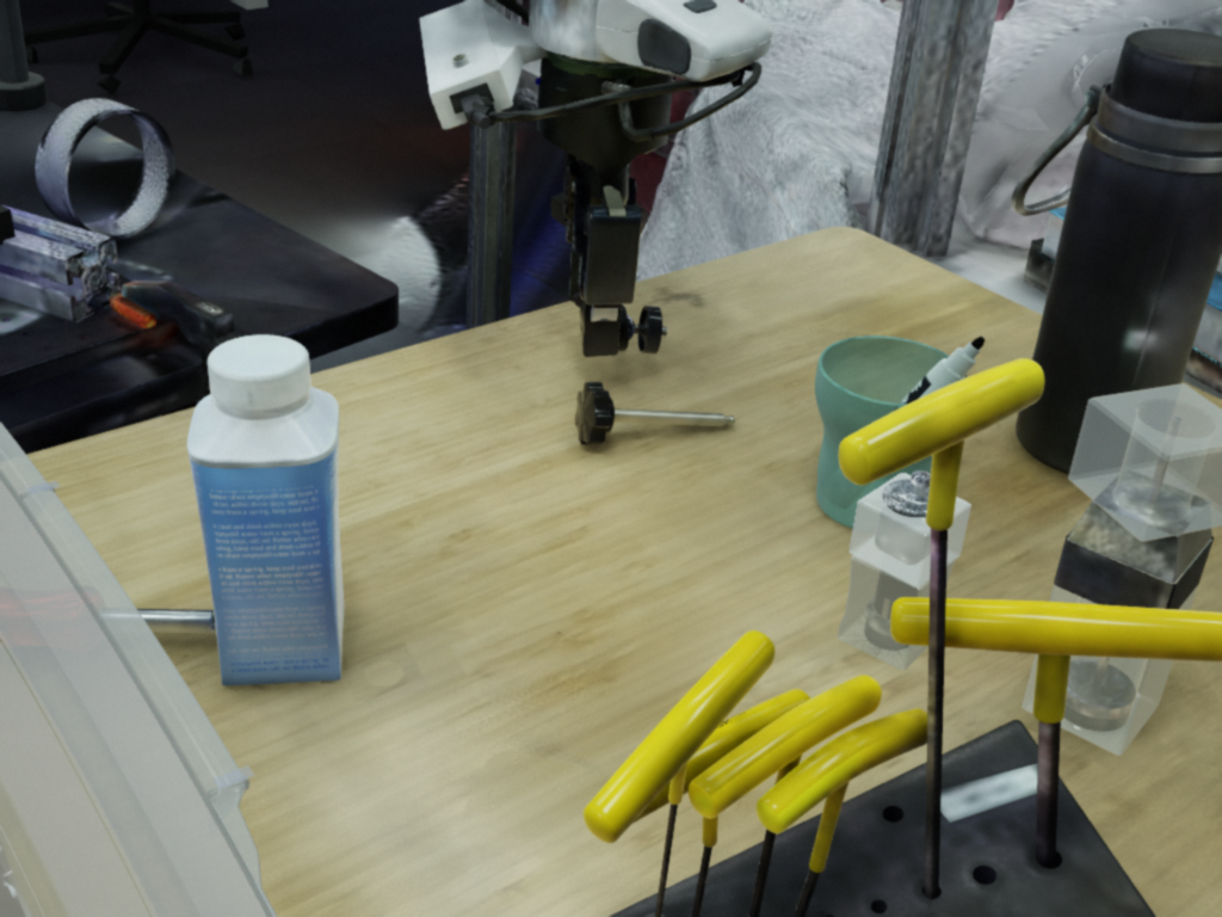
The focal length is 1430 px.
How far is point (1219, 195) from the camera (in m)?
0.71
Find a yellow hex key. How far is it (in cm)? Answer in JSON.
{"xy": [795, 725], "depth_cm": 43.4}
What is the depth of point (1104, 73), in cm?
129.8
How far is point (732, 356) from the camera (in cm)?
91.1
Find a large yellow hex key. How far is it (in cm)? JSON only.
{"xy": [1036, 627], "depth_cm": 44.8}
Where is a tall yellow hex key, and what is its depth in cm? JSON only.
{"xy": [878, 449], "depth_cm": 38.8}
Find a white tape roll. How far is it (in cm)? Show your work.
Position in the image: (56, 167)
Opposite edges: (39, 145), (171, 189)
Apparent size = √((171 − 39)² + (189 − 145)²) = 139 px
Actual size ≈ 10.1 cm
Distance = focal length × actual size ÷ apparent size = 1430 × 10.1 ÷ 139 = 103.9 cm
